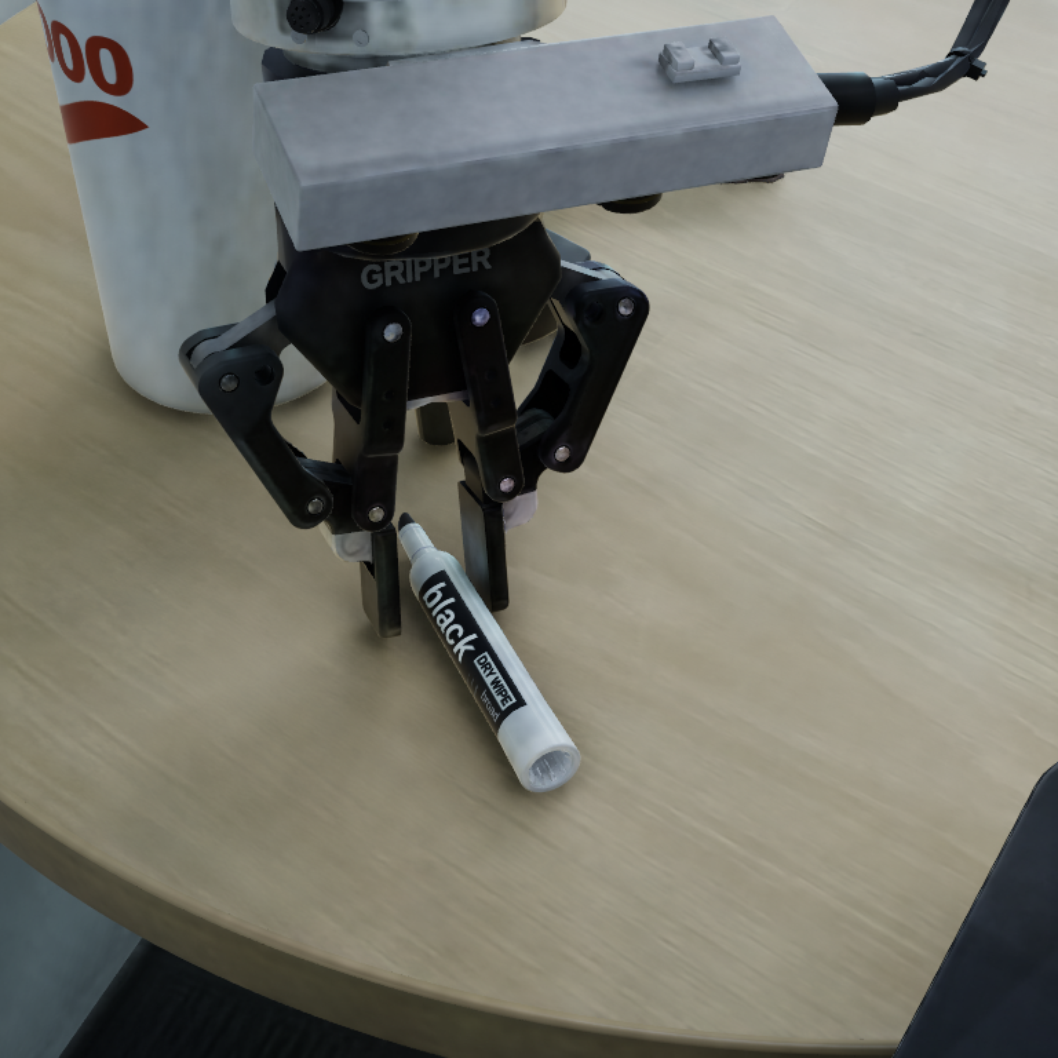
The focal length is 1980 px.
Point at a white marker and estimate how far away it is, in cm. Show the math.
Location: (482, 652)
Edges: (454, 664), (505, 636)
Apparent size = √((505 - 454)² + (664 - 636)²) = 58 px
Actual size ≈ 1.7 cm
Distance from the camera = focal length · actual size / apparent size = 1980 · 1.7 / 58 = 58.0 cm
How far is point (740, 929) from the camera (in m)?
0.521
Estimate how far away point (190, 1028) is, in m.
1.296
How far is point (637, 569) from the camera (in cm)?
62.6
